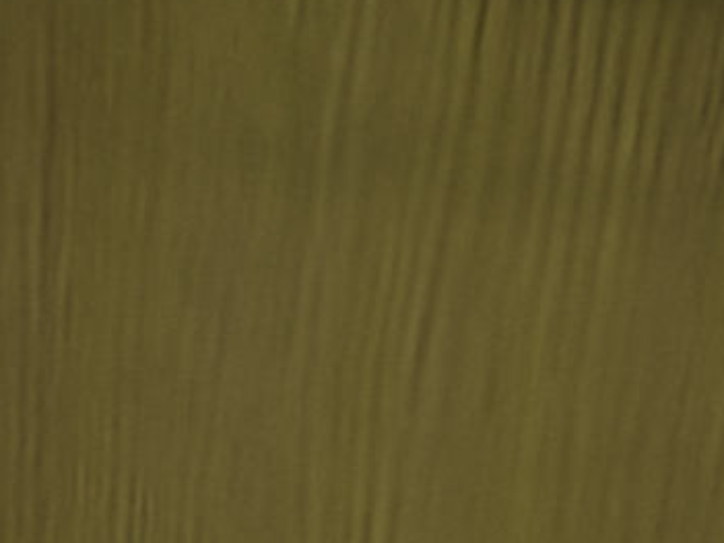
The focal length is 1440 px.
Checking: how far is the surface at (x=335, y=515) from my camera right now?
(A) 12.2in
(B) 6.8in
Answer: A
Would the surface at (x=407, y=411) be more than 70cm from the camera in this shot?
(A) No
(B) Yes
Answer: A
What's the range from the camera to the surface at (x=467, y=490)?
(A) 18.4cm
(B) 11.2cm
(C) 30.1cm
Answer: C
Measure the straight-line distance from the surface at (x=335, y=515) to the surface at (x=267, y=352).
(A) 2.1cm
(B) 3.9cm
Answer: B
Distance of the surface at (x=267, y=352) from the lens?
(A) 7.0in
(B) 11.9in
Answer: B
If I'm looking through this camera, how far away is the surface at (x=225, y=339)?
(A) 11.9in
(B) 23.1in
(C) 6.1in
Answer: A
